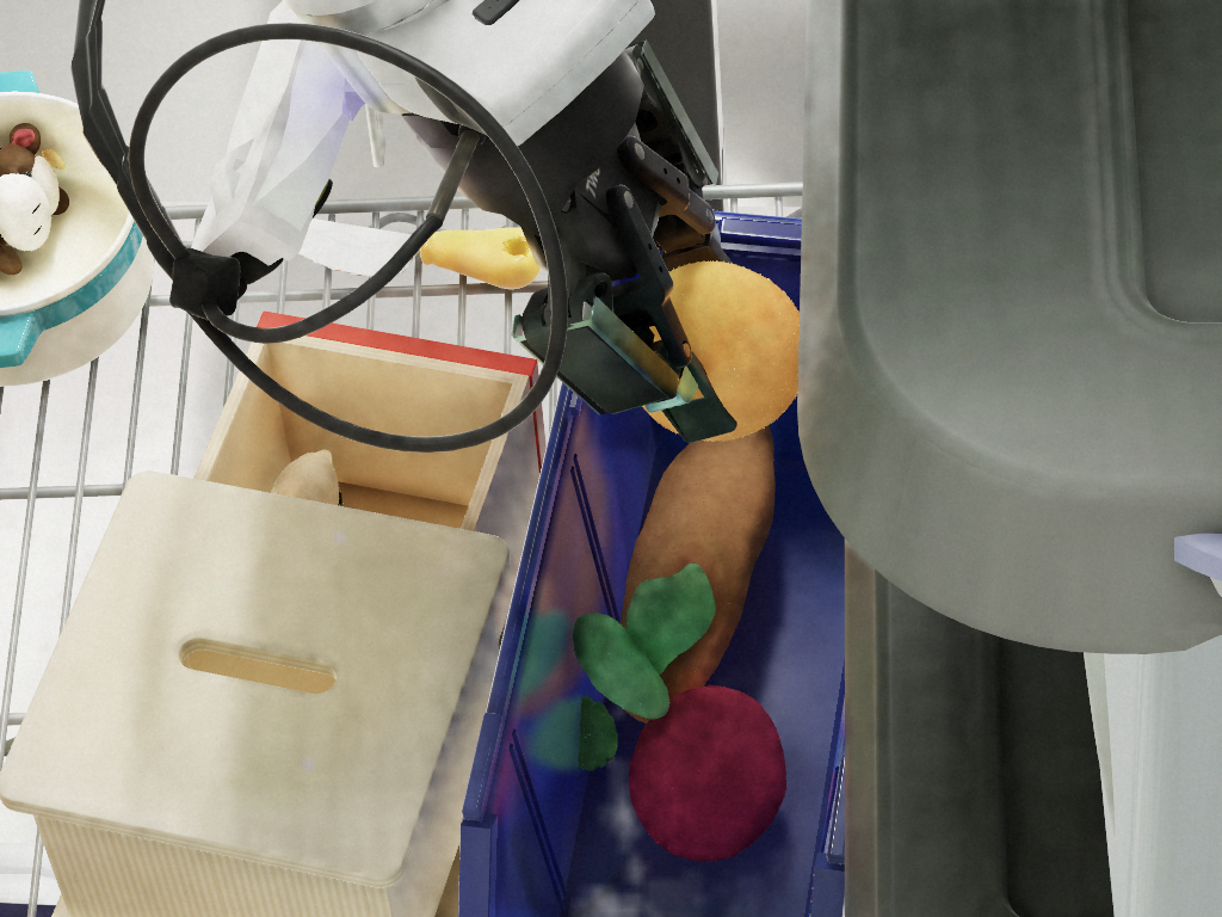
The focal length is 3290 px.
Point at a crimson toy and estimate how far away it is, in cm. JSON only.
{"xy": [721, 781], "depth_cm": 123.5}
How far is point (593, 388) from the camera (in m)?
1.127
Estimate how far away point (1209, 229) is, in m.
0.676
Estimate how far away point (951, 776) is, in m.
0.930
